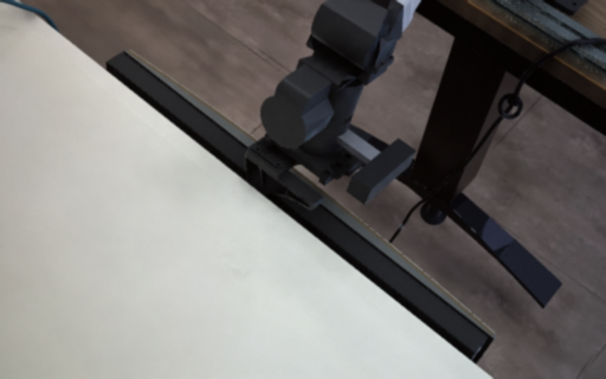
i need the depth for pixel x=375, y=377
(in meters)
Answer:
0.84m
i need the depth for pixel x=238, y=7
(in meters)
Answer:
2.23m
Of pixel x=193, y=57 and the black cable near x=547, y=57, which has the smaller depth?
Answer:
the black cable near x=547, y=57
Given pixel x=585, y=74 and pixel x=514, y=159, return the one closer to the camera.
Answer:
pixel x=585, y=74
